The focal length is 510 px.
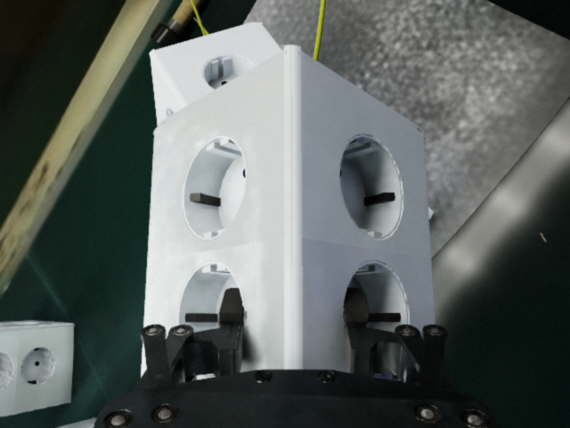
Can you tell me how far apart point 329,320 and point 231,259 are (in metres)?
0.041

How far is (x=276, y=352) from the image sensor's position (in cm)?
15.7

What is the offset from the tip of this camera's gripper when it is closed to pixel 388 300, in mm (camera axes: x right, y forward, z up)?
(38, 19, 2)

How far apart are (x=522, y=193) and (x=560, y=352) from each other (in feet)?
0.358

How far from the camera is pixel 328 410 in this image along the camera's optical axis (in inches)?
4.67

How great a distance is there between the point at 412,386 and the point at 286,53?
0.112 metres

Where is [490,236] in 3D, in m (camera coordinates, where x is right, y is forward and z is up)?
(0.148, 0.372, -0.016)

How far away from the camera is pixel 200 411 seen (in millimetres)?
118

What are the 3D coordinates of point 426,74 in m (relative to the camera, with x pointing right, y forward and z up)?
(0.112, 0.410, 0.111)

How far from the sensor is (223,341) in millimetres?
157

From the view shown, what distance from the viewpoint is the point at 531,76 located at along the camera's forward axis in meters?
0.368

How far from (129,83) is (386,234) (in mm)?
487

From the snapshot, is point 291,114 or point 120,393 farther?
point 120,393

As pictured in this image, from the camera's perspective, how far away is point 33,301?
2.114 feet

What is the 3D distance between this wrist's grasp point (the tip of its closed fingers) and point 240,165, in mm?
66

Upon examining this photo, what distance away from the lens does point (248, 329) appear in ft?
0.550

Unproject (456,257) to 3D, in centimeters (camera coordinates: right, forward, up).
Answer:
(12.7, 38.2, -3.2)

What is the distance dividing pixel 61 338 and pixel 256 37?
0.409 meters

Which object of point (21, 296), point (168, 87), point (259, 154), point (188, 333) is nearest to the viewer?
point (188, 333)

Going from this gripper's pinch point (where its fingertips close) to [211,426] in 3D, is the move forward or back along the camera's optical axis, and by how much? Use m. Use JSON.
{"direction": "back", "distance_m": 0.070}

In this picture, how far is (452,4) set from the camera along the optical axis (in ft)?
1.330

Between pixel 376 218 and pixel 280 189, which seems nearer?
pixel 280 189

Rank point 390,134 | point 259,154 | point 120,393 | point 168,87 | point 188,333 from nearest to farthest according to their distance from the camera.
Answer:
point 188,333
point 259,154
point 390,134
point 168,87
point 120,393

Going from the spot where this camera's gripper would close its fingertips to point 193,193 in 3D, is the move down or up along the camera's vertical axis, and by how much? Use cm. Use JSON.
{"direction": "up", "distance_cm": 4.4}

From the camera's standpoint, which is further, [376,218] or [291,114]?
[376,218]

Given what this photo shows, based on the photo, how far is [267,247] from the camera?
0.167m

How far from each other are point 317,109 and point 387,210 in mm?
57
